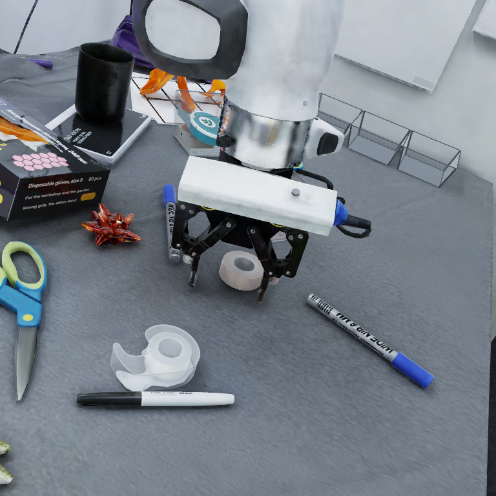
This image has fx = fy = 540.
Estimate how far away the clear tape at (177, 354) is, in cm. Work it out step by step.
Real size ≈ 8.0 cm
Opposite edges: (116, 378), (196, 343)
Size in the image = √((196 - 116)² + (378 - 343)²) = 87 px
Depth = focal length × real size / size in the image = 540 × 8.0 / 87 = 49.7 cm
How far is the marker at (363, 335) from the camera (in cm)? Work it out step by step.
Real size ≈ 12.1 cm
Opposite edges: (308, 296), (394, 357)
Size in the image = √((394 - 308)² + (357 - 296)²) = 105 px
Depth = focal length × real size / size in the image = 540 × 12.1 / 105 = 62.2 cm
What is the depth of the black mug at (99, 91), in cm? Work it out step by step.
Real size ≈ 12.9 cm
Opposite edges: (94, 123), (108, 44)
Size in the image = √((108 - 94)² + (123 - 44)²) = 80 px
Depth = focal length × real size / size in the image = 540 × 12.9 / 80 = 87.1 cm
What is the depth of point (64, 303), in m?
0.55
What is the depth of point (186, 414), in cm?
47.9
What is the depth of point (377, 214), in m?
0.91
